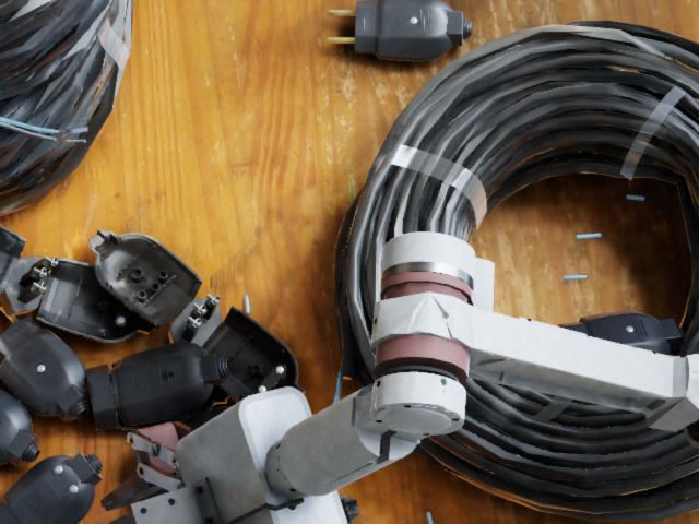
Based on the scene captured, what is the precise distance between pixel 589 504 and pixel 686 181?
0.677 ft

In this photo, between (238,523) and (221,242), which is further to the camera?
(221,242)

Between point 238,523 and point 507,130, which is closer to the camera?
point 238,523

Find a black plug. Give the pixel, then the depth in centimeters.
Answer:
[430, 39], 160.6 centimeters

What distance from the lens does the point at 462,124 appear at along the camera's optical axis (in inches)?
60.02

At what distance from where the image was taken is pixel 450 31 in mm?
1608

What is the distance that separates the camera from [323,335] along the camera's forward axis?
1.575 meters

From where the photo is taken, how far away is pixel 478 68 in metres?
1.535

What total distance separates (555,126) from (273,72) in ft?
0.677

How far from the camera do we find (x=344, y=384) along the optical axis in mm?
1565

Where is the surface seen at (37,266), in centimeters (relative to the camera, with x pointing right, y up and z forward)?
(-19.2, -0.3, 156.7)

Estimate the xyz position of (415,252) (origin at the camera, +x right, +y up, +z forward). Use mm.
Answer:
(32, 5, 1252)

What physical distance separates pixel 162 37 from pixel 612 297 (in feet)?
1.100

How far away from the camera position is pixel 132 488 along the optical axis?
1.471m

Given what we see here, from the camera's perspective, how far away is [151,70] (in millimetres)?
1636

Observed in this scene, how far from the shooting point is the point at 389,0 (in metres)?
1.620

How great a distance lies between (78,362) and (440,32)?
12.13 inches

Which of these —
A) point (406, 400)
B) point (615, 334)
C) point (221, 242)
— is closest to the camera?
point (406, 400)
